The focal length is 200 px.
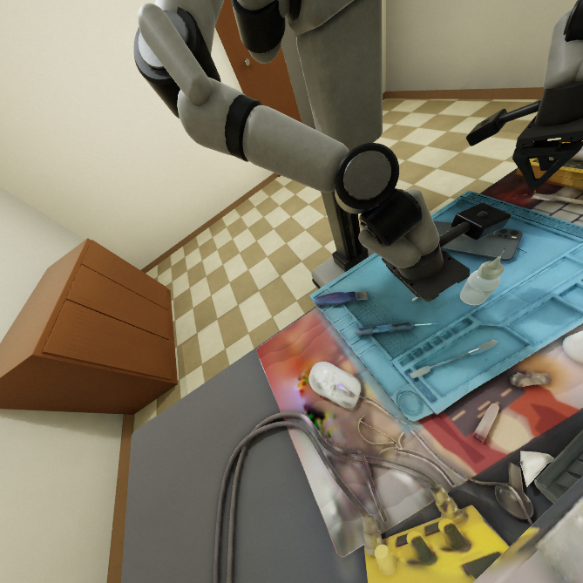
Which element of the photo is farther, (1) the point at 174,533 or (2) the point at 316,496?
(1) the point at 174,533

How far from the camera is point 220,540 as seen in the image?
32.8 cm

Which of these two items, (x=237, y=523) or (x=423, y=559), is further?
(x=237, y=523)

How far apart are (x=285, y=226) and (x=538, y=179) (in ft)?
5.635

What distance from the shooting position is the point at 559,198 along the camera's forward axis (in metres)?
0.430

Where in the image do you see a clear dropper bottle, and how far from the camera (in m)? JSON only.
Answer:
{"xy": [475, 293], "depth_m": 0.354}

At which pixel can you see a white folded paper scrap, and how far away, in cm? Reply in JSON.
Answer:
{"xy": [530, 469], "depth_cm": 26.8}

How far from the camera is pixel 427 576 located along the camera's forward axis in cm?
21.7

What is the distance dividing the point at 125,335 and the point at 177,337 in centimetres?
46.8

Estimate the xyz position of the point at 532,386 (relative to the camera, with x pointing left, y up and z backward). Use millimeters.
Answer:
(-333, -134, -312)

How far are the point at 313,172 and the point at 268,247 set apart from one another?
1.694 m

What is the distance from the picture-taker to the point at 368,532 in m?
0.271

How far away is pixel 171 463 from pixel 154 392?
1.238 meters

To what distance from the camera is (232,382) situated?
1.534 ft

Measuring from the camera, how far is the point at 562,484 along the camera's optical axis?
0.802ft

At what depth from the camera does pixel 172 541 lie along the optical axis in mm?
346

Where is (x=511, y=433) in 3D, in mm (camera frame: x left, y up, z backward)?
(-289, -190, -295)

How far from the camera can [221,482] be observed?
0.370m

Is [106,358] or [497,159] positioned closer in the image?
[106,358]
